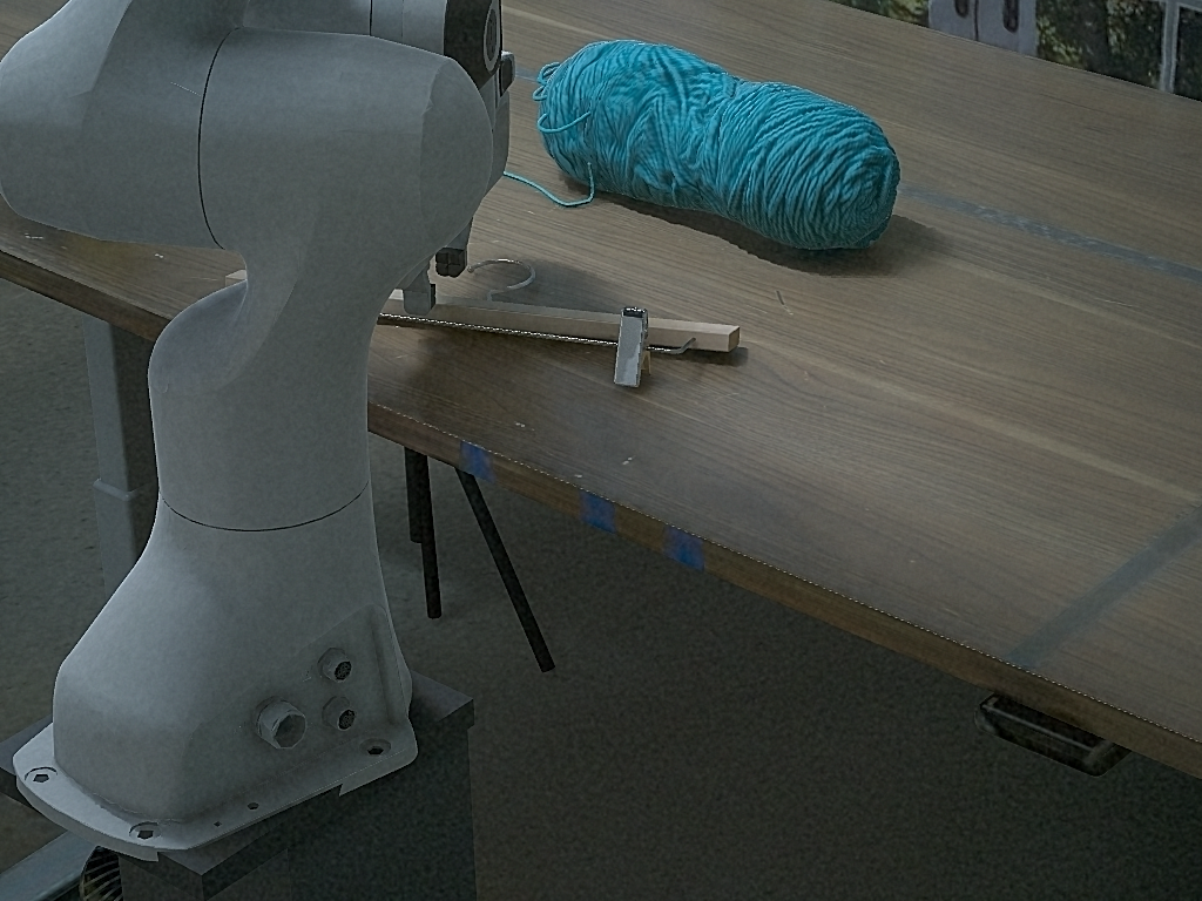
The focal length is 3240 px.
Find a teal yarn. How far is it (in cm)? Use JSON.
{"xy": [796, 171], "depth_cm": 220.0}
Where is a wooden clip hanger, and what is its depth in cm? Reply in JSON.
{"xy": [573, 322], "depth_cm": 213.7}
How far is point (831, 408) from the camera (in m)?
2.061
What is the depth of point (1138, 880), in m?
3.053
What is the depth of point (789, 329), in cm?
216.0
